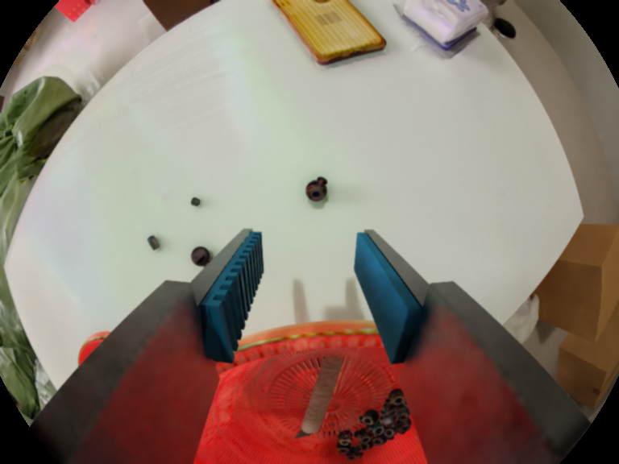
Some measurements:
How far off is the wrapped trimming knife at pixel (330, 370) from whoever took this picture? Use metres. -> Roughly 0.167m.
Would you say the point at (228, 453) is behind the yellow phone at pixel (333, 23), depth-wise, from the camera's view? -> No.
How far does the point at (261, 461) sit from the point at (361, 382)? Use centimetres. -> Roughly 14.0cm.
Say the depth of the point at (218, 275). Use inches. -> Roughly 2.0in.
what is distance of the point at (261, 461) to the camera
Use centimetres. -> Roughly 15.5cm.
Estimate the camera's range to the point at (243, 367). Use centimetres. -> Roughly 16.4cm.
